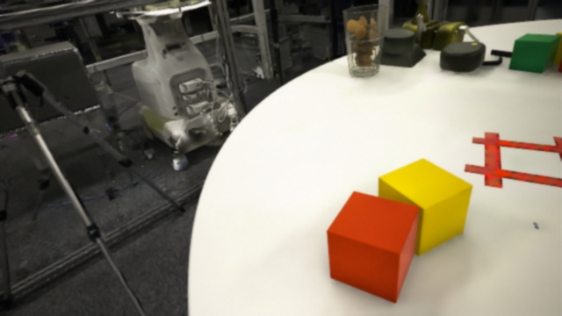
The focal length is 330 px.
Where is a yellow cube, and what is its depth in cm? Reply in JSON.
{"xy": [415, 182], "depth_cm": 26.3}
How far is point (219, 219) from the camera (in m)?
0.33
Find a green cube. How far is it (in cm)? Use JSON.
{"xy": [522, 56], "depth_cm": 55.1}
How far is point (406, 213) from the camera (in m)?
0.23
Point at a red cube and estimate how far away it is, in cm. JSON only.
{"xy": [364, 256], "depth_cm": 22.1}
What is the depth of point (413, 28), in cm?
74.5
